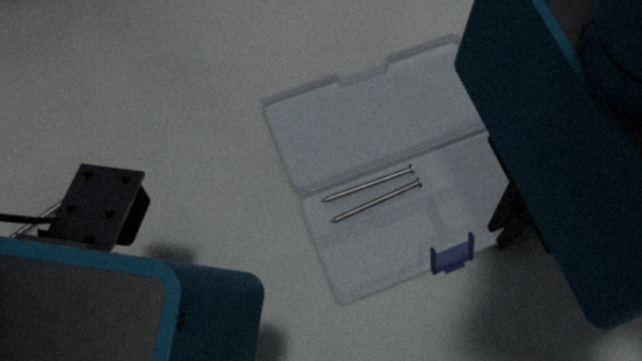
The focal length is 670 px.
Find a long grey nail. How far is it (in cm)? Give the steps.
Position in the image: (349, 191)
Opposite edges: (328, 201), (413, 168)
Size in the image = √((413 - 328)² + (201 - 168)²) = 91 px
Actual size ≈ 5.3 cm
Distance = focal length · actual size / size in the image = 670 · 5.3 / 91 = 39.0 cm
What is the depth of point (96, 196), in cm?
26.3
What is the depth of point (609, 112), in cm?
21.6
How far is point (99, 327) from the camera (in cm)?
17.5
